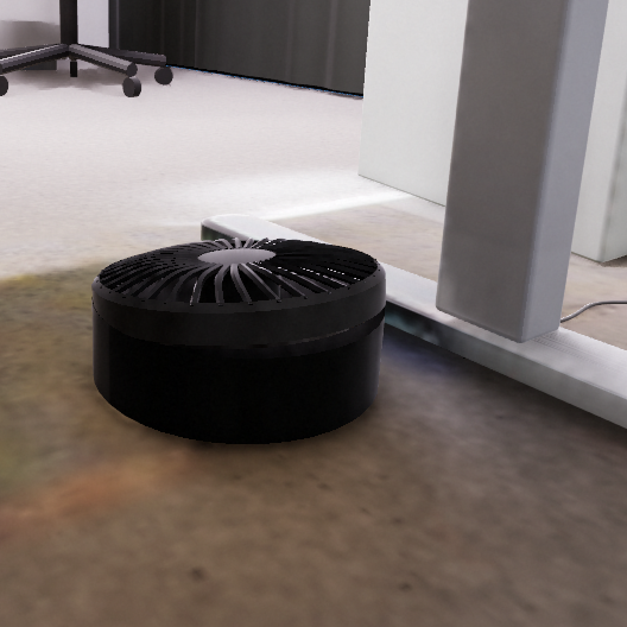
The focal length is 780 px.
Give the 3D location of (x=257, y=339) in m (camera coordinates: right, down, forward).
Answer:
(-0.034, 0.014, 0.469)

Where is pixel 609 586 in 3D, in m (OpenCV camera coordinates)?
(0.138, 0.126, 0.414)

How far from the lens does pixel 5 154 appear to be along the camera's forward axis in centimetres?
126.4

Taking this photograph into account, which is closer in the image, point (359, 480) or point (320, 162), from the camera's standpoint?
point (359, 480)

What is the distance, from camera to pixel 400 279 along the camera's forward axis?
27.34 inches

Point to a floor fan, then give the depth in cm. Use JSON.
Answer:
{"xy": [309, 363], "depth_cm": 48.7}

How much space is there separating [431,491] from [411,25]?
2.602 ft

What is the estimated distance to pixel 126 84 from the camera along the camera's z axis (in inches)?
81.36

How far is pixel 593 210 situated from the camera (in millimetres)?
883

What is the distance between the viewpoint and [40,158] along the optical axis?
125.2 cm

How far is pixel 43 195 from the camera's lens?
1.03 metres

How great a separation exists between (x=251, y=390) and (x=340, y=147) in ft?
3.53

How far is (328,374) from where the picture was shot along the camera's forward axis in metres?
0.50

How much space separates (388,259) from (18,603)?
580mm

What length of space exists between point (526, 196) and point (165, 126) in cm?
121.9

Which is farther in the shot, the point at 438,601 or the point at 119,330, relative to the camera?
the point at 119,330

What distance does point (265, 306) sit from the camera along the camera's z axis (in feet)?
1.53
